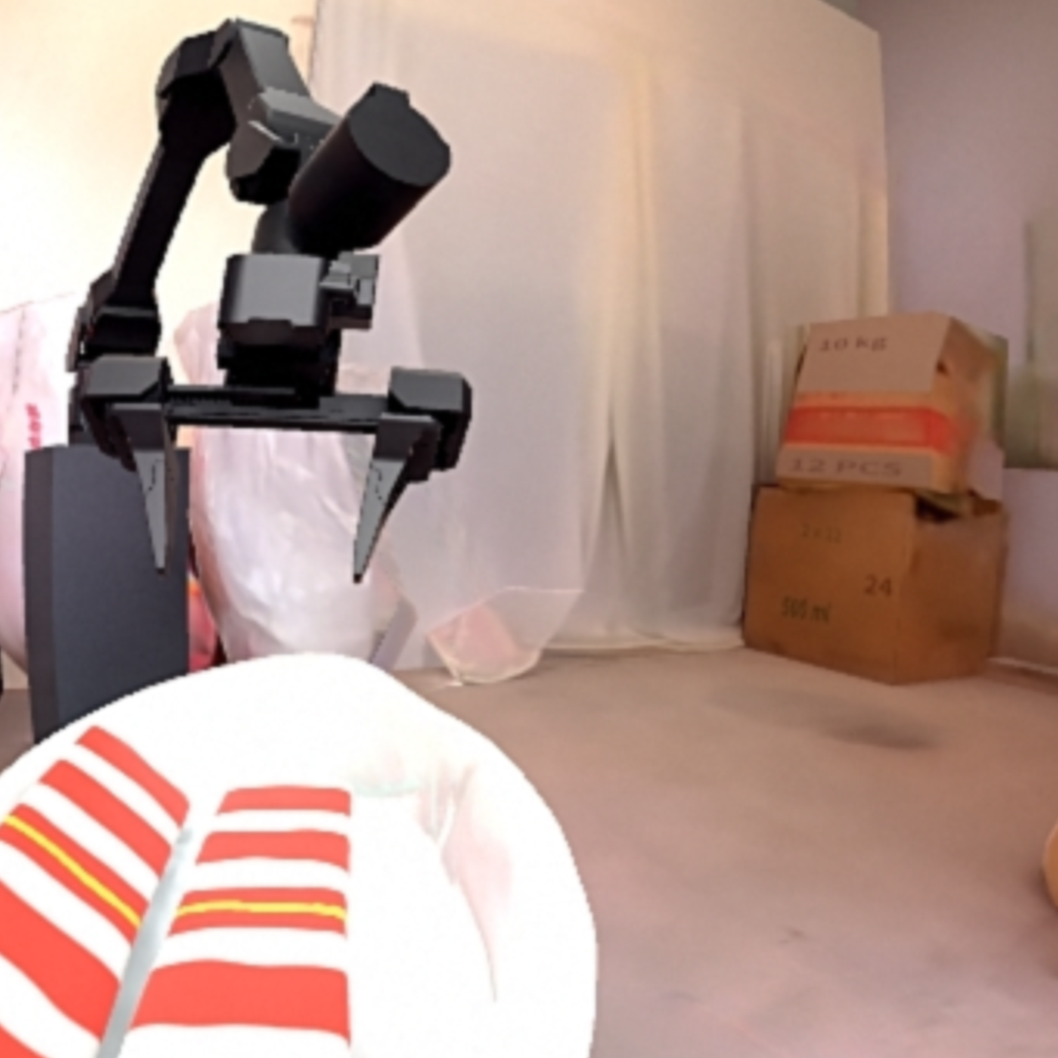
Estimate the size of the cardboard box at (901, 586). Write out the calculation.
True size ≈ 64.0 cm
Opposite edges: (745, 576), (992, 592)
Size in pixels = √((992 - 745)² + (592 - 576)²) = 248 px
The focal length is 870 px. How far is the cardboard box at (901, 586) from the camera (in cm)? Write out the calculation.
Depth = focal length × true size / size in pixels = 870 × 64.0 / 248 = 224.5 cm
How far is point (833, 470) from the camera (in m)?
1.985
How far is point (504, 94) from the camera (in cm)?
164.9
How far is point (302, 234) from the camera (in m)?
0.377
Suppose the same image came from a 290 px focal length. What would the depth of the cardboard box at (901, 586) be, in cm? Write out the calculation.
Depth = focal length × true size / size in pixels = 290 × 64.0 / 248 = 74.8 cm
